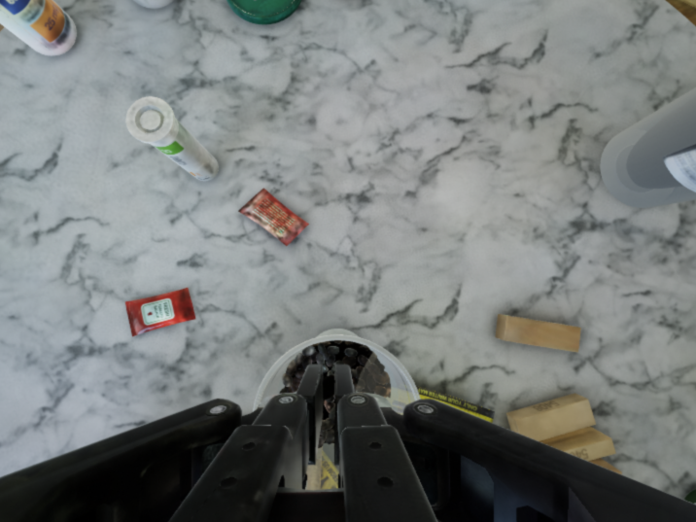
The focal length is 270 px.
Along the camera's viewing axis, the small red packet located at column 264, row 210 is 274 mm out.
The camera sees the small white tube located at column 205, row 164 at a depth of 257 mm.
Along the camera's viewing axis, pixel column 245, row 353 is 271 mm out.
The segment joining the small white tube located at column 205, row 164 and pixel column 552, row 434 has a length of 422 mm.
The z-distance from the camera to pixel column 552, row 434 is 265 mm.
The segment joining the small red packet located at column 264, row 210 and pixel column 245, row 353 has a length of 146 mm.
Going straight from pixel column 555, row 179 to pixel column 435, row 301 covers 186 mm.
Pixel column 609, row 453 has a depth from the camera of 256 mm.
